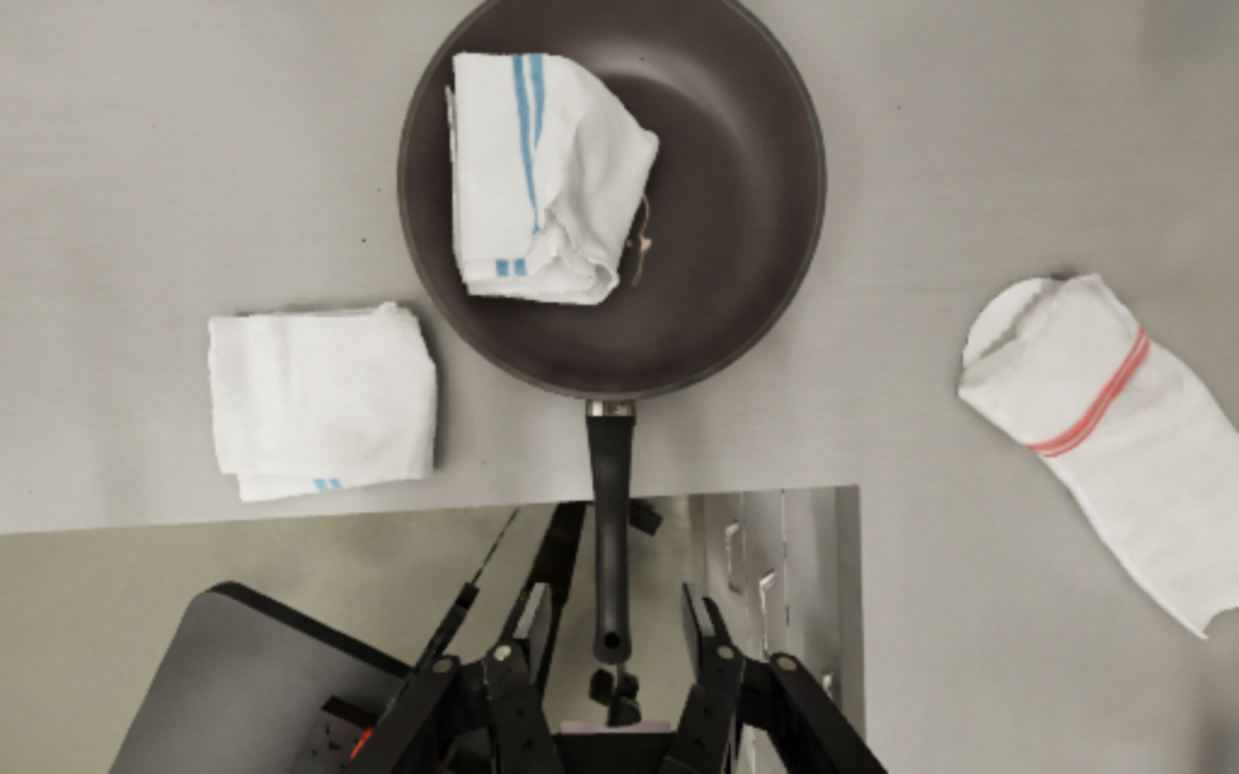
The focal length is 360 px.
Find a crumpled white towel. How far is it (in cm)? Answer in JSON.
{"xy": [538, 187], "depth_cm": 23.2}
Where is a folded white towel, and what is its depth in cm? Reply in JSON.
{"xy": [318, 378], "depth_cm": 30.3}
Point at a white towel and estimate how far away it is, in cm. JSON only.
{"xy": [1068, 385], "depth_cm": 30.4}
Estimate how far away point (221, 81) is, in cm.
31.2
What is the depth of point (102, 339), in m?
0.324
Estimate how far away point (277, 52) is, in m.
0.311
